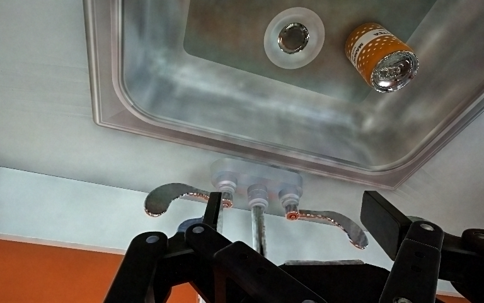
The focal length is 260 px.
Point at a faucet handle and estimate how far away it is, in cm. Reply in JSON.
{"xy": [162, 199], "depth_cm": 31.1}
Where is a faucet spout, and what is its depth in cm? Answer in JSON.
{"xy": [256, 240], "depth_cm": 33.1}
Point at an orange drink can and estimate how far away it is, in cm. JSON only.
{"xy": [375, 54], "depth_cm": 30.6}
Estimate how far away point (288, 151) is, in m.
0.374
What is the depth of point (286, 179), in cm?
39.4
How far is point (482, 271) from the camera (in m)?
0.103
